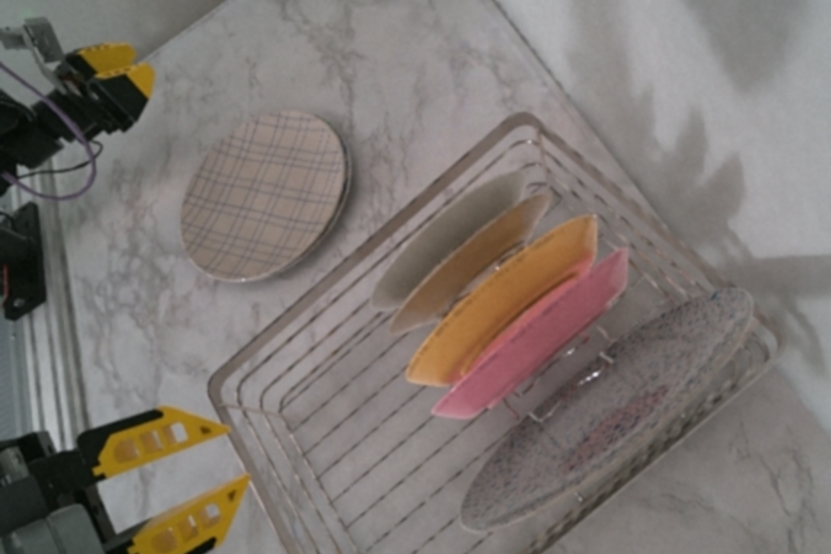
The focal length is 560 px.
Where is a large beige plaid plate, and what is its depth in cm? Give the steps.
Location: (238, 186)
Opposite edges: (193, 264), (329, 128)
Size in the image = √((329 - 193)² + (264 - 128)²) = 192 px
Physical size ≈ 24.2 cm
Distance from the camera = focal length · physical size / size in the image = 560 · 24.2 / 192 = 70.6 cm
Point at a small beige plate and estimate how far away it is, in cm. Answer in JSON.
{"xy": [435, 285], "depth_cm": 42.4}
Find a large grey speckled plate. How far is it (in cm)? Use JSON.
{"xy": [577, 436], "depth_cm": 38.6}
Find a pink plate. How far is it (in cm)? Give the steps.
Location: (490, 386)
Opposite edges: (447, 417), (627, 264)
Size in the image = √((627 - 447)² + (417 - 264)²) = 236 px
Physical size ≈ 16.8 cm
Distance from the camera = focal length · physical size / size in the image = 560 · 16.8 / 236 = 39.9 cm
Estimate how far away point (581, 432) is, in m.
0.387
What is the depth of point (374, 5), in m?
0.791
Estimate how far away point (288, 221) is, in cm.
69.3
